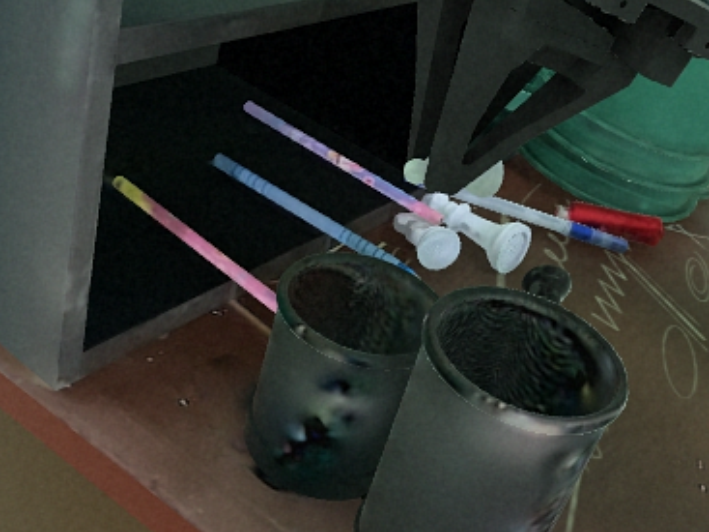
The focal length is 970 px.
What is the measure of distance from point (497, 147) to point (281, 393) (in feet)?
0.380

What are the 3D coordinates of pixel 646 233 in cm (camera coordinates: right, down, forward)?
(17.5, -2.0, 57.9)

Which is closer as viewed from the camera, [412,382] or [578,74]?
[412,382]

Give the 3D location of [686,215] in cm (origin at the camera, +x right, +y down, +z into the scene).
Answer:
(21.9, -3.3, 63.4)

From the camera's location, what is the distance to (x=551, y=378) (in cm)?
32.5

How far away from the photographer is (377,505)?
317 mm

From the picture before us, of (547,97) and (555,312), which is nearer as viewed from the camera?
(555,312)

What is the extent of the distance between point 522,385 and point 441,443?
0.197ft

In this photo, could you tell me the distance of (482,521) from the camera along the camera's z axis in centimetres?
28.9

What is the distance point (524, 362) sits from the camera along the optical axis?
1.079 feet

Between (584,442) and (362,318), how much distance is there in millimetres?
127

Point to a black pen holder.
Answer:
(445, 397)

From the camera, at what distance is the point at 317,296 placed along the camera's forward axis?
375 millimetres

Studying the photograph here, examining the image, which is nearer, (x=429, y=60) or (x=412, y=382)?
(x=412, y=382)

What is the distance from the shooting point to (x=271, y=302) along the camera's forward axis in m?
0.419

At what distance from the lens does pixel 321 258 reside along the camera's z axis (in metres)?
0.362

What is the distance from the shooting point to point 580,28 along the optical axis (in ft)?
0.993

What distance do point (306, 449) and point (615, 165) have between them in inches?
13.05

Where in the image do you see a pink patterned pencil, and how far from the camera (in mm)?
[128,186], 465 mm
